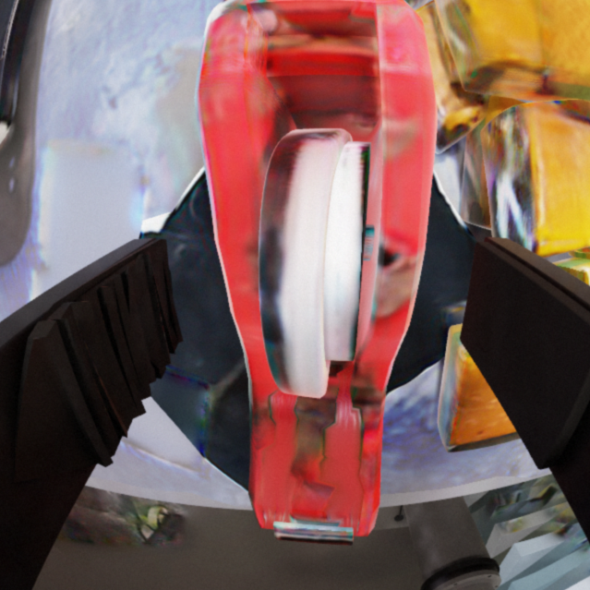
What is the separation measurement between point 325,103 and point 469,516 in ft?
2.36

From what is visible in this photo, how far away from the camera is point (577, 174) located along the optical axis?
11.2 centimetres

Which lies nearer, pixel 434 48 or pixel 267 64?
pixel 267 64

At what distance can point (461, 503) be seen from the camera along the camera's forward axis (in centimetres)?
55.0

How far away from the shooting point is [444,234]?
0.19 metres

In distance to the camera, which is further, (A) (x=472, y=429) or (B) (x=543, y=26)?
(A) (x=472, y=429)

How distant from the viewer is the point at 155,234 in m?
0.20

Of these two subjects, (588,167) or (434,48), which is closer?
(588,167)

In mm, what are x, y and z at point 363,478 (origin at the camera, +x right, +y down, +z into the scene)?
(26, 71, 120)

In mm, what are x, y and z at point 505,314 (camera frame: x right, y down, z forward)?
(41, 4, 60)

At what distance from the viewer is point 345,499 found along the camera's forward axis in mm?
114

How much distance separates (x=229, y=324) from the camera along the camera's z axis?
0.21 metres

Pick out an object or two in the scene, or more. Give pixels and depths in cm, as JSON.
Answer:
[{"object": "white roll", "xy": [308, 186], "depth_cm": 7.9}]

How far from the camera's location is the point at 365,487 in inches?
4.62

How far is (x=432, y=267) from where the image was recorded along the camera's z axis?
0.20 m

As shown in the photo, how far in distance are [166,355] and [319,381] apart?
0.04 m

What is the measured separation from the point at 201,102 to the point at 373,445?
0.452 feet

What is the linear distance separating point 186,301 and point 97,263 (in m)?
0.15
